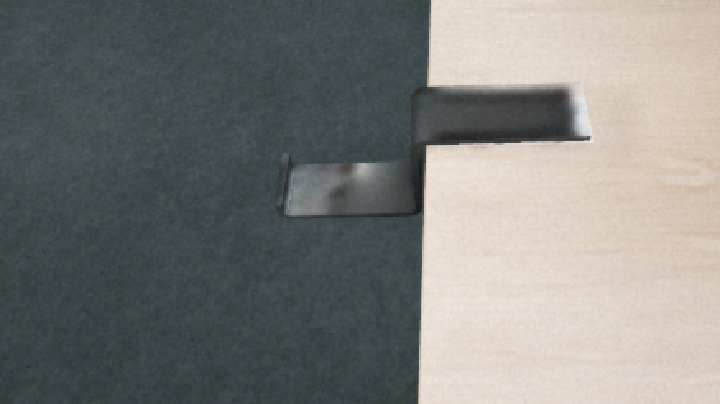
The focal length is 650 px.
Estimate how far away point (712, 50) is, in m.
0.19
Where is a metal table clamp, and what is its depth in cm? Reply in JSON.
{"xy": [454, 110], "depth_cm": 17.3}
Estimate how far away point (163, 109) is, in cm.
100.6
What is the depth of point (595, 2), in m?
0.20
